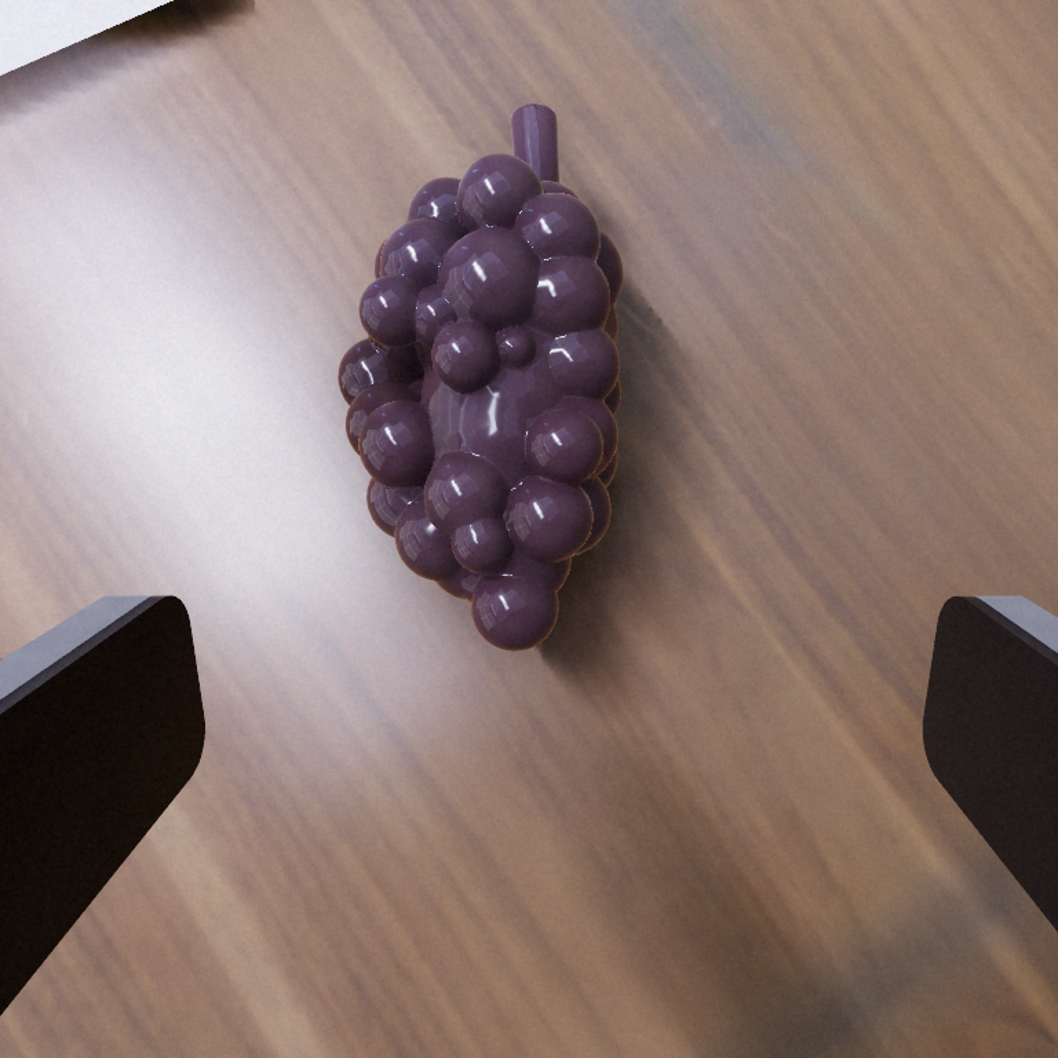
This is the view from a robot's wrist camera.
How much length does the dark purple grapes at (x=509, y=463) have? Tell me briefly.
Maybe 10.9 cm.
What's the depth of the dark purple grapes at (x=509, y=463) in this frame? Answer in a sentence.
It's roughly 17.7 cm from the lens.
